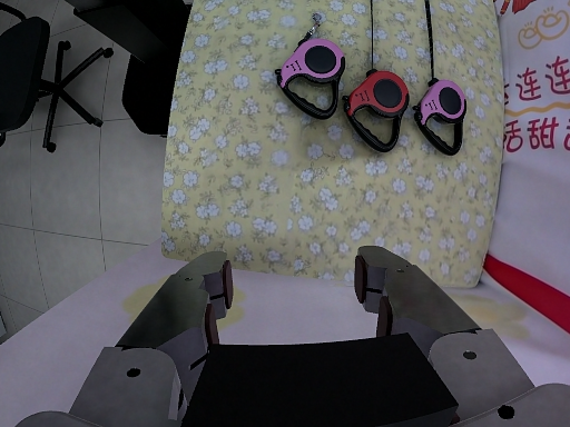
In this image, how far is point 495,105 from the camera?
0.387 meters

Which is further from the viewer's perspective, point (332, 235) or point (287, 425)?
point (332, 235)

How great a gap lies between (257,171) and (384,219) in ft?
0.704

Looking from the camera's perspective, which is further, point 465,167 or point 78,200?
point 78,200

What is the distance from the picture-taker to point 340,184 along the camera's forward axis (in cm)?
41.1

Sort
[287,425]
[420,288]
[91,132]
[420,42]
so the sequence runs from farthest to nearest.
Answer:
1. [91,132]
2. [420,42]
3. [420,288]
4. [287,425]

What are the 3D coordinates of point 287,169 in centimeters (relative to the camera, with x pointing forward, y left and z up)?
(40.7, -0.4, 6.6)

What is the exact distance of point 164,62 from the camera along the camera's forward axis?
62.3 cm

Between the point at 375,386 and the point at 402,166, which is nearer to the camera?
the point at 375,386

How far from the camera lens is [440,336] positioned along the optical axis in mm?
83

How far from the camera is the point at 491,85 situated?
0.380 meters

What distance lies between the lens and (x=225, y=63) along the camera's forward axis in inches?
14.86

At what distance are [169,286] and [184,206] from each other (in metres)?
0.300

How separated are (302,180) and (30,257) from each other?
1870 millimetres

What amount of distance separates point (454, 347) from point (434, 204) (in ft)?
1.321

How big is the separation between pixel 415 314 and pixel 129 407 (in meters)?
0.106

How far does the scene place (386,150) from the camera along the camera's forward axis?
0.380m

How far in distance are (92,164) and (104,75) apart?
0.459 m

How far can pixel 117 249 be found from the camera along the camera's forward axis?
1.197m

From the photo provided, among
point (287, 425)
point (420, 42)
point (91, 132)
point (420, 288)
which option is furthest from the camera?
point (91, 132)

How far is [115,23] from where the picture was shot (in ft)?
1.223

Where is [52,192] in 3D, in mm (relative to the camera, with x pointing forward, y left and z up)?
(1142, 1295, 115)

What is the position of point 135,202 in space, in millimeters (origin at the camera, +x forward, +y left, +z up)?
(1159, 705, 50)
